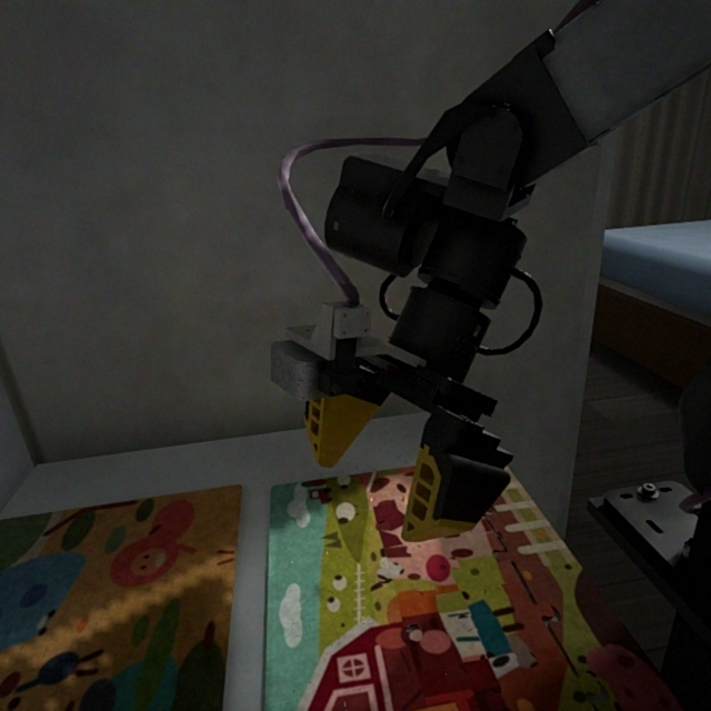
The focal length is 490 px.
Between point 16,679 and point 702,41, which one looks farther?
point 16,679

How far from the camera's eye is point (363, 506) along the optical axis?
0.436 metres

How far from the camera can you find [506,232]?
29.7cm

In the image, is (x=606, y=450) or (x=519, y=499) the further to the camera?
(x=606, y=450)

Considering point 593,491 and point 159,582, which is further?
point 593,491

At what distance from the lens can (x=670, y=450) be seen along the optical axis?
5.621 ft

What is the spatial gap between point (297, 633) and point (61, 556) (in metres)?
0.219

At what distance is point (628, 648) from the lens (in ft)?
0.987

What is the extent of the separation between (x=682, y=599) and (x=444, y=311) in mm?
244

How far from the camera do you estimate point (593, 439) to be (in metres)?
1.805

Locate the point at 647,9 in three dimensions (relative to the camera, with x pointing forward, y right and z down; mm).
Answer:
(220, 131, -156)

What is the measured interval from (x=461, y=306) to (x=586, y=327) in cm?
35.6

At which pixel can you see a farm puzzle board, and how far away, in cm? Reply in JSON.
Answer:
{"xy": [367, 664], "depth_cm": 30.1}

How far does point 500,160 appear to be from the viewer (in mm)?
251

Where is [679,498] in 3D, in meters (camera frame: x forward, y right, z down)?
(0.390, 0.258, 0.114)

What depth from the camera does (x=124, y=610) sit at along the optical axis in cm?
34.9

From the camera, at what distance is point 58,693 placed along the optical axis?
297mm

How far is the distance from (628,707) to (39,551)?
43.9 cm
